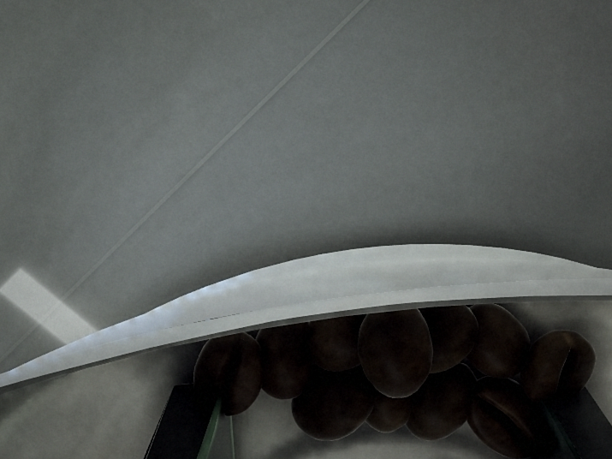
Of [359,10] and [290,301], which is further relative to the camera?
[359,10]

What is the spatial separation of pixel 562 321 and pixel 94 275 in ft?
0.181

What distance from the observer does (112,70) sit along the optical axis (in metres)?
0.063

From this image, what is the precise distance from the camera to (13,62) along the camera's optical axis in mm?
63

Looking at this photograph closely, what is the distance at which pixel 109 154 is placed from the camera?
0.217ft

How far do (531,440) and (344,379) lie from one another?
0.024 meters

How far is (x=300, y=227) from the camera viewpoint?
0.228 ft

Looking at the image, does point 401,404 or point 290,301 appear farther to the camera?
point 401,404

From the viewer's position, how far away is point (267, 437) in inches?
3.10

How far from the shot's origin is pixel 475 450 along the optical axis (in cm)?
7.8

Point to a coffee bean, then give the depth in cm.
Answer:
(500, 346), 6.6 cm

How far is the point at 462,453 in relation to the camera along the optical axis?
0.078 meters

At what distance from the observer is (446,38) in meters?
0.062

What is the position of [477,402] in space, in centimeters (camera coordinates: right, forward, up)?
(2.0, 6.9, -2.0)

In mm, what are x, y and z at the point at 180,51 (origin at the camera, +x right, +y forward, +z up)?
(-13, 62, 18)

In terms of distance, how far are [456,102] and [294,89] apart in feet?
0.057
